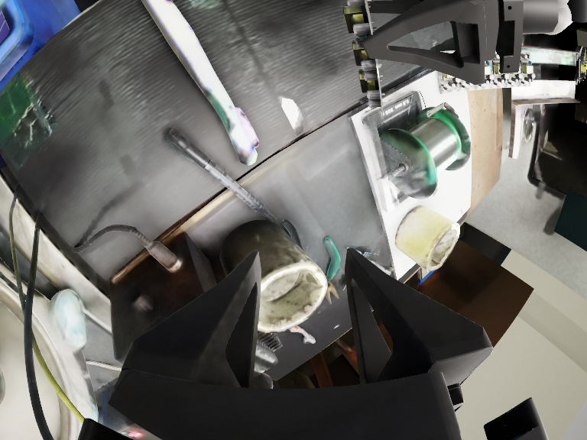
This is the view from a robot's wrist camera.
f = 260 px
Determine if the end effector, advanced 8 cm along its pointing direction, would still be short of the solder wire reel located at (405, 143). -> Yes
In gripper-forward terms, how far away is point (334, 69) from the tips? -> 21 cm
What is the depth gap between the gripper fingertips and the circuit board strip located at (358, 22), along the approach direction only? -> 9 cm
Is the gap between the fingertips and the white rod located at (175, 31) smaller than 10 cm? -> No
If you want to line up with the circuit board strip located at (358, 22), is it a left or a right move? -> Right
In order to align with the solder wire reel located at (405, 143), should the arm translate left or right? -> Right
